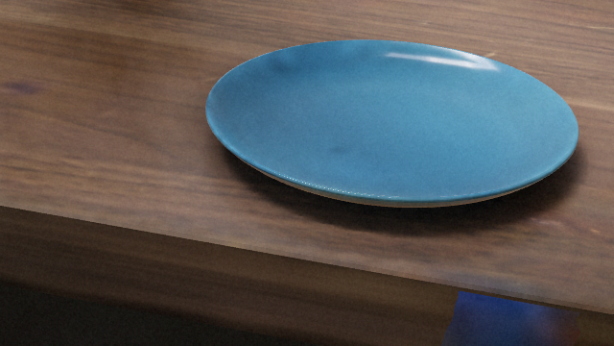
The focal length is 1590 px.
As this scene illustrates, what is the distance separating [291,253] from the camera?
37.5cm

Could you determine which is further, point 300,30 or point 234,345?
point 234,345

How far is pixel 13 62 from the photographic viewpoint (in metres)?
0.47

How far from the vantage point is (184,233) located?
38.1 cm

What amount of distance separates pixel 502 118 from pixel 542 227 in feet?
0.18

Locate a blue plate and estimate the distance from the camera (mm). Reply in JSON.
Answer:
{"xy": [368, 92], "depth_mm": 451}

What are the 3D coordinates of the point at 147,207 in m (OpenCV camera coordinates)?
(-0.039, 0.008, 0.391)

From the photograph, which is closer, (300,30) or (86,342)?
(300,30)

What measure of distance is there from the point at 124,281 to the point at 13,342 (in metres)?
1.54

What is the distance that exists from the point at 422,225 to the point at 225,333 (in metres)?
1.56

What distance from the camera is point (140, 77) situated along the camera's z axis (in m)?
0.46

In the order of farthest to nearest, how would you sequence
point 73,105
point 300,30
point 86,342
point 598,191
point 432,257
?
1. point 86,342
2. point 300,30
3. point 73,105
4. point 598,191
5. point 432,257

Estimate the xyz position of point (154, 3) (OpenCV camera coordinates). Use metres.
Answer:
(-0.049, -0.055, 0.512)

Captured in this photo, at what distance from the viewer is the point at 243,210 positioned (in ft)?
1.28

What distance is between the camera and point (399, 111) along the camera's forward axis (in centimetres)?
44.1

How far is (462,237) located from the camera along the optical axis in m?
0.39

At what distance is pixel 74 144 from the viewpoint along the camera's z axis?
419 millimetres

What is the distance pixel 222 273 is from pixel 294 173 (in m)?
0.04
